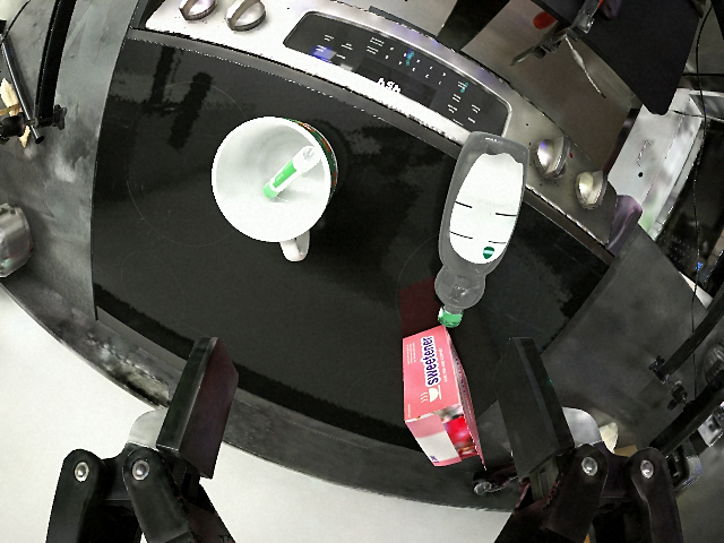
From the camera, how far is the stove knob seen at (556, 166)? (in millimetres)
309 millimetres
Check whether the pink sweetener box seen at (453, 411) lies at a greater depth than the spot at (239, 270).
no
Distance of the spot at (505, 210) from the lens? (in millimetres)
308 millimetres
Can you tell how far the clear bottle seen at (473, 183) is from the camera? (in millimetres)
300 millimetres
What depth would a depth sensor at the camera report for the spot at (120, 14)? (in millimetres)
254 millimetres
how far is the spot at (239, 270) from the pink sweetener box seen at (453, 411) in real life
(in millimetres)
333 millimetres
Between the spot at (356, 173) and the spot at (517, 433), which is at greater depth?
the spot at (356, 173)
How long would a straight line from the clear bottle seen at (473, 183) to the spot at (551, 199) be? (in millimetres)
133 millimetres
